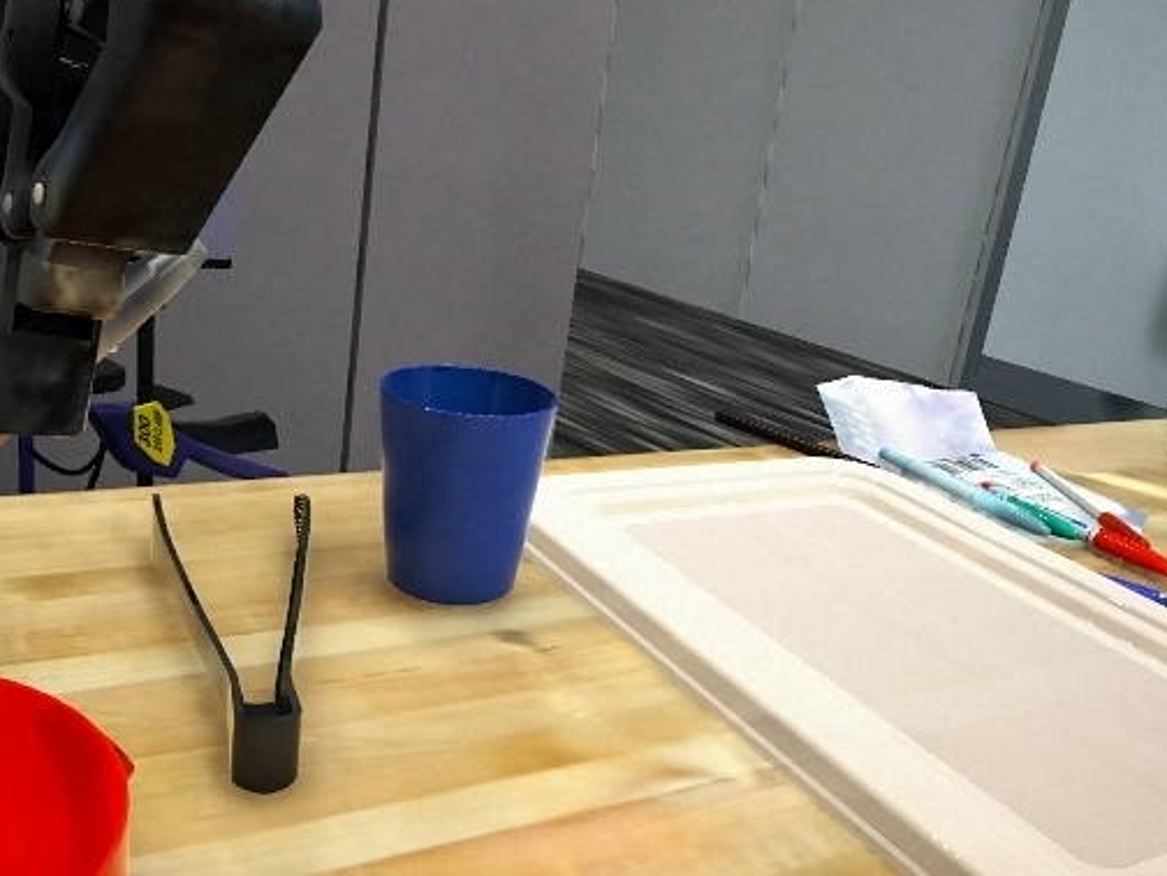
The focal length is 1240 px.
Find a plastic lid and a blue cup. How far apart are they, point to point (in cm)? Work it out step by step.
Plastic lid: at (1045, 745), depth ~ 49.7 cm
Blue cup: at (485, 469), depth ~ 53.8 cm
Difference in the image plane ~ 25.3 cm
Depth difference = 53.8 - 49.7 = 4.1 cm
Straight-line distance = sqrt(difference in the image plane**2 + depth difference**2) = sqrt(25.3**2 + 4.1**2) = 25.6 cm
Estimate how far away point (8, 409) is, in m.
0.244
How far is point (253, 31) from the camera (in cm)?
19.6
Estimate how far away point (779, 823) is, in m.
0.437
